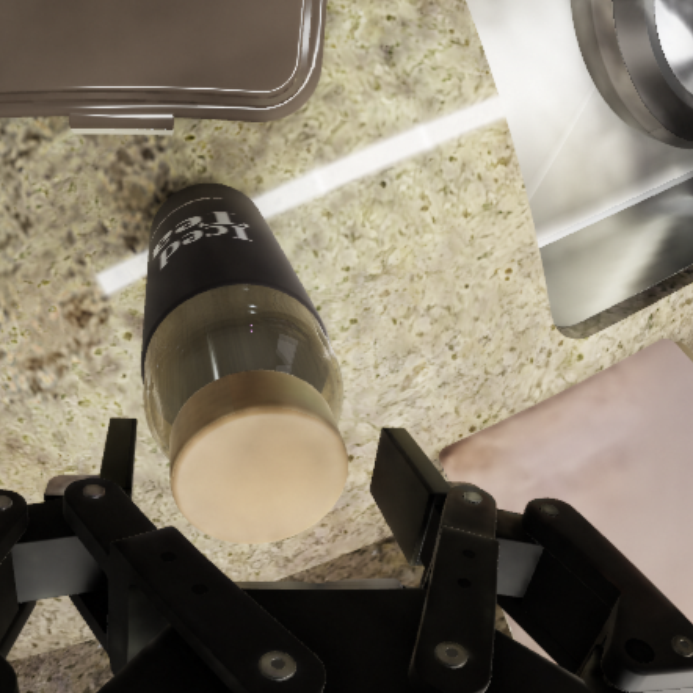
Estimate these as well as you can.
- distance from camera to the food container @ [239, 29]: 24.2 cm
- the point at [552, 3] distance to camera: 48.9 cm
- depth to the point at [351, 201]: 37.1 cm
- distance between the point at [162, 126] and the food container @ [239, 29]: 5.9 cm
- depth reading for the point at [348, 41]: 32.7 cm
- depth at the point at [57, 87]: 23.0 cm
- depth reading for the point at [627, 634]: 9.5 cm
